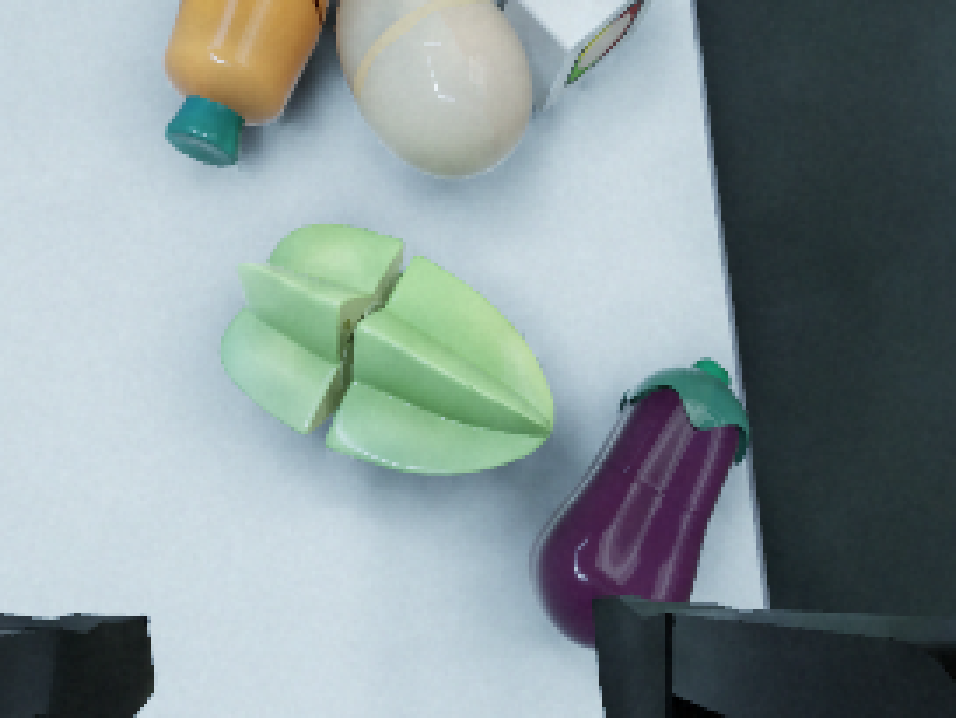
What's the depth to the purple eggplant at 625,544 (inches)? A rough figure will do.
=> 8
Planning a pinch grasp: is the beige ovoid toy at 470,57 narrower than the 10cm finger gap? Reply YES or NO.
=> YES
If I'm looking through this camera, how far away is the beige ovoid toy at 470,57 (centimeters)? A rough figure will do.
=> 21
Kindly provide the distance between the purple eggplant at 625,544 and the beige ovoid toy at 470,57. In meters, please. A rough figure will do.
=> 0.11
